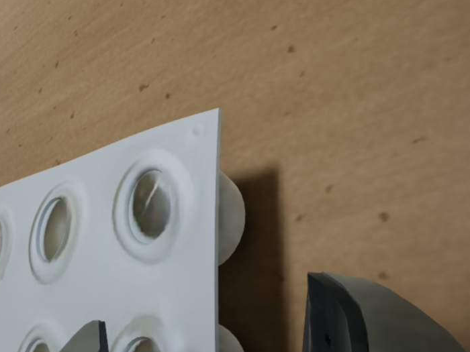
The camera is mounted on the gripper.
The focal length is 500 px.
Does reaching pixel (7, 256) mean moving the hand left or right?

left

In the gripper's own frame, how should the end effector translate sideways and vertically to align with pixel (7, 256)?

8.2 centimeters left, 2.4 centimeters down

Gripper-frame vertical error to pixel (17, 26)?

8.0 centimeters up

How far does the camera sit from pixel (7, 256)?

~22.7 centimeters

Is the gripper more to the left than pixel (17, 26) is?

nope

